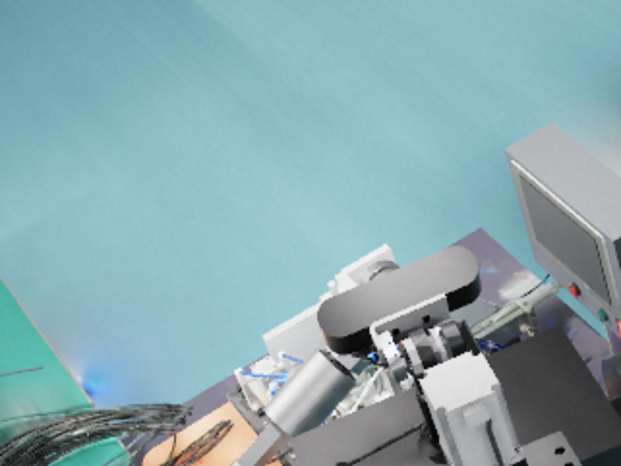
The spot at pixel (579,58) is at a depth of 4.22m.
Looking through the camera, the flat orange board at (209,461) is about 2.62m away.
For the spot at pixel (264,439) versus the spot at pixel (262,273), closer to the camera is the spot at pixel (264,439).
